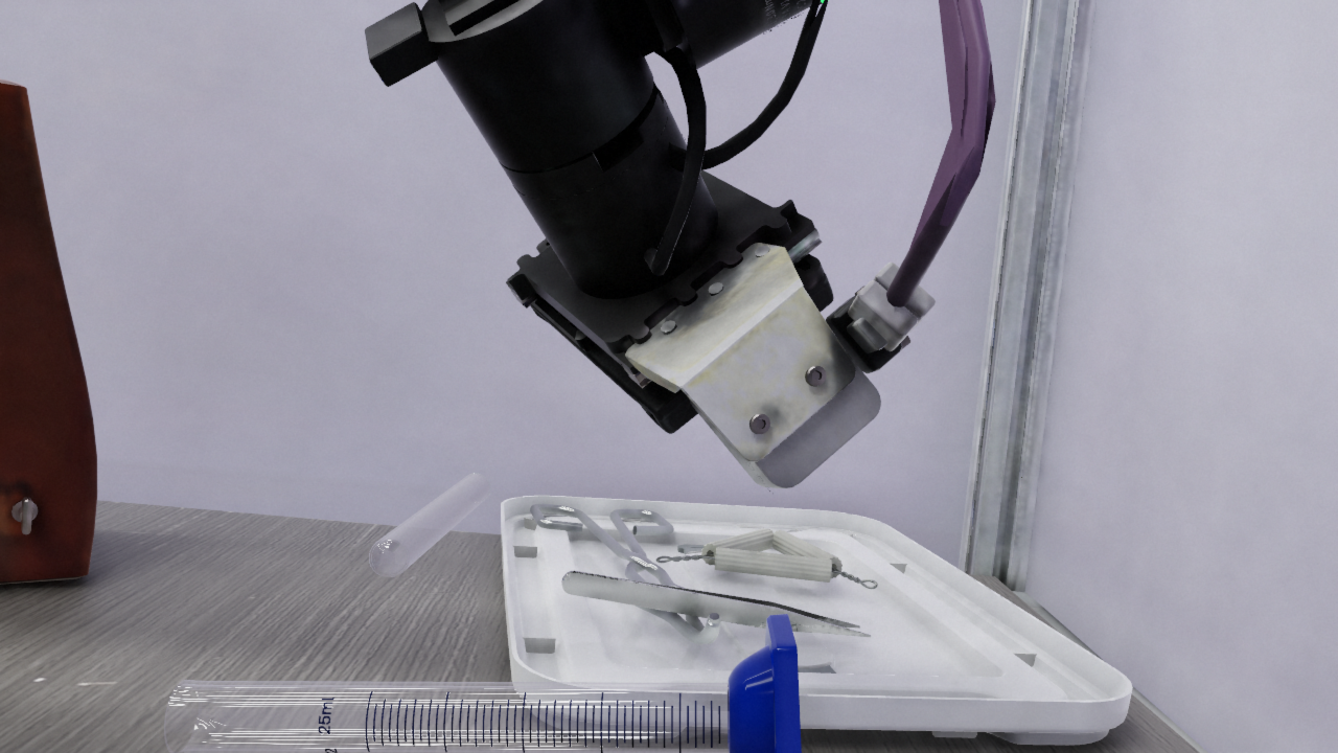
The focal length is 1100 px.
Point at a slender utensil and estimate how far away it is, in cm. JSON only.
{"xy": [679, 602], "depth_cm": 42.6}
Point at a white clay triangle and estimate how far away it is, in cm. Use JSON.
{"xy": [799, 562], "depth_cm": 51.7}
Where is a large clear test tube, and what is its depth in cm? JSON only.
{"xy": [405, 537], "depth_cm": 49.8}
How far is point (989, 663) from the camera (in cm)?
42.0
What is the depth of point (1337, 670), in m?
0.37
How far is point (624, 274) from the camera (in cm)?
36.3
